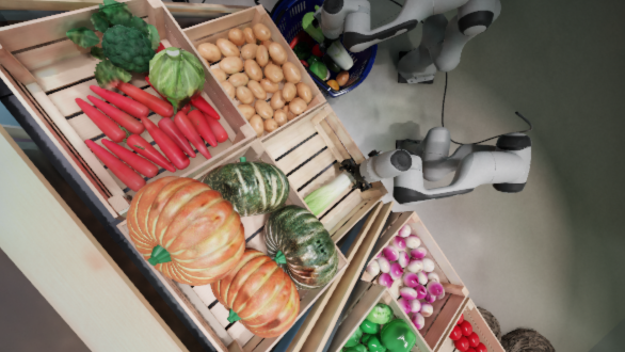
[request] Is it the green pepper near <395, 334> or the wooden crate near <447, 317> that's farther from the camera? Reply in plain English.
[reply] The wooden crate is further away.
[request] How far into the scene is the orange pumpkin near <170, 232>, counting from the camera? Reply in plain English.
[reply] Looks like 44.7 cm.
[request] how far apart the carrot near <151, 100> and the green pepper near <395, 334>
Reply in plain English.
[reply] 91.4 cm
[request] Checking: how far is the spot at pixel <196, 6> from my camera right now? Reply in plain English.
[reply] Approximately 89.3 cm.
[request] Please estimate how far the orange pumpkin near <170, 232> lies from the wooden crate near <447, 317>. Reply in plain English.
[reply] That's roughly 114.5 cm.
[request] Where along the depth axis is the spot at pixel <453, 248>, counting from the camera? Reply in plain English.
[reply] Maybe 168.0 cm.
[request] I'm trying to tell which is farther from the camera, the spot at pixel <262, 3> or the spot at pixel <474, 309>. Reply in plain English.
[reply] The spot at pixel <262, 3>, by depth.
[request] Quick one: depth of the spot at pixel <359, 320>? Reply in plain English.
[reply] 72.6 cm.
